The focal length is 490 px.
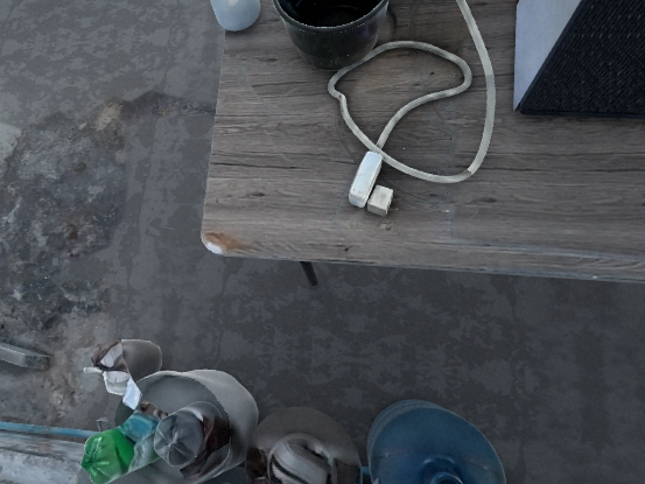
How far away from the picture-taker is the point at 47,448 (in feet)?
4.005

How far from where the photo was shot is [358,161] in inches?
29.04

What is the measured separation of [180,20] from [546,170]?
141.5cm

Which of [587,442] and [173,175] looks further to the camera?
[173,175]

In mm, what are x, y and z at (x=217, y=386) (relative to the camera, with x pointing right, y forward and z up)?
(-242, 1087, -320)

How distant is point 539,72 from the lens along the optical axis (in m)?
0.653

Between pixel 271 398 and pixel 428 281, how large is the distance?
51.2 cm

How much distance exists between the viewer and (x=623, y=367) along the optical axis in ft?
4.294

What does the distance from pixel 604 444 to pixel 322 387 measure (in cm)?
61.5

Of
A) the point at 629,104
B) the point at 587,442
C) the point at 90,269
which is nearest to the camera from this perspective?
the point at 629,104

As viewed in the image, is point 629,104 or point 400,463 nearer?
point 629,104

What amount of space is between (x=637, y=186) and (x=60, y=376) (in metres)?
1.395

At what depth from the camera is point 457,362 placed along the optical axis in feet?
4.337

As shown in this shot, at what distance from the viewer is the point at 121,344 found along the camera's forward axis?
1063mm

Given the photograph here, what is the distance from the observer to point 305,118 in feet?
2.492

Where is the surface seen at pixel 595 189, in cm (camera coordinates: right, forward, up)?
(33.4, 71.0, 7.1)

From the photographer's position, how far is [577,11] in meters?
0.541
